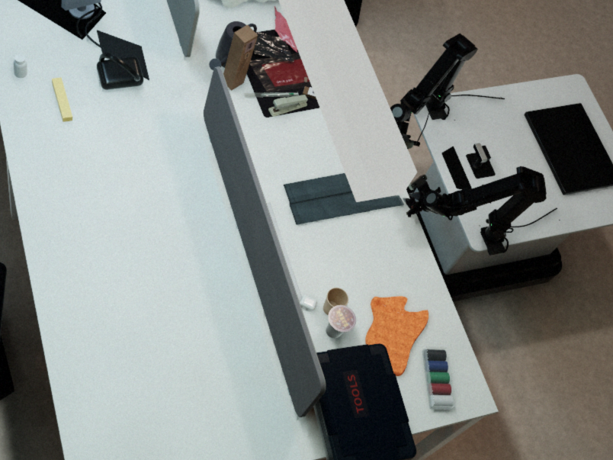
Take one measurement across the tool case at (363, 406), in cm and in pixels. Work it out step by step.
Physical size ≈ 28.2 cm
Edge pixels: (316, 419), (402, 397)
Apparent size = √((402 − 316)² + (419 − 397)²) = 89 px
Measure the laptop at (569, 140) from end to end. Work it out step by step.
Physical size ≈ 38.0 cm
Edge pixels: (553, 107), (593, 189)
Apparent size = √((593 − 553)² + (189 − 107)²) = 91 px
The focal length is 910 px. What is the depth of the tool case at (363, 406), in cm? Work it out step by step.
Depth = focal length × physical size ÷ apparent size = 910 × 28.2 ÷ 89 = 288.3 cm
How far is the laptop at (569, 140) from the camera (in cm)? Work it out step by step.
Depth = focal length × physical size ÷ apparent size = 910 × 38.0 ÷ 91 = 380.0 cm
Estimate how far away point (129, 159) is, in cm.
323.8
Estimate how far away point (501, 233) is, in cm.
323.2
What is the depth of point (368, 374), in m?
2.893
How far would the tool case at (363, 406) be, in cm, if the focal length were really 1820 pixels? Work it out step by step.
Depth = focal length × physical size ÷ apparent size = 1820 × 28.2 ÷ 89 = 576.7 cm
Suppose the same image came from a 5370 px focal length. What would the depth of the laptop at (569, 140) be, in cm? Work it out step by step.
Depth = focal length × physical size ÷ apparent size = 5370 × 38.0 ÷ 91 = 2242.4 cm
